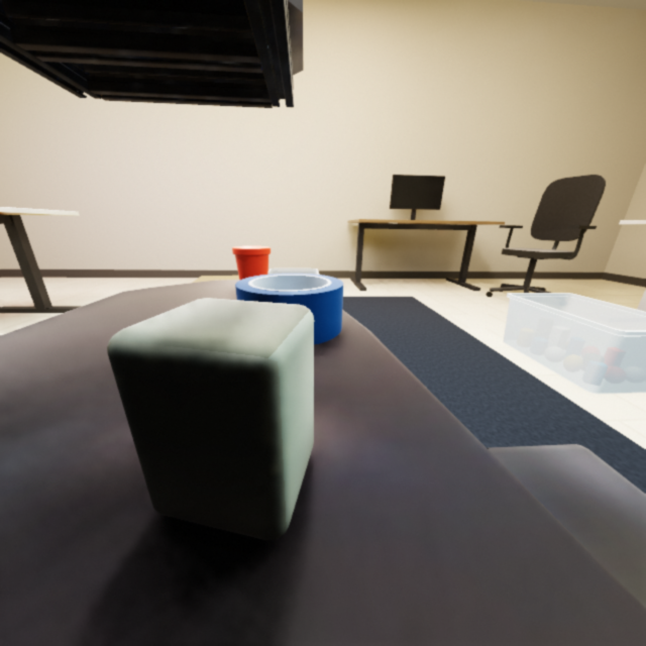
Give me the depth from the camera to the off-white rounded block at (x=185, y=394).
roughly 6.8 cm
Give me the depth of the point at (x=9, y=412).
roughly 14.3 cm
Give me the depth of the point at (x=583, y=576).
roughly 7.9 cm
